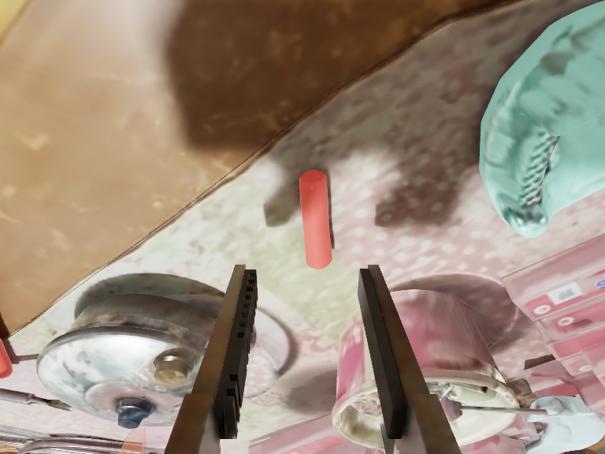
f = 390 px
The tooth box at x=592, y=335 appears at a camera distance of 0.188 meters.
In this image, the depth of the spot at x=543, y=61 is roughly 0.107 meters.
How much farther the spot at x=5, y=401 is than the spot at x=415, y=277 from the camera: 0.079 meters.
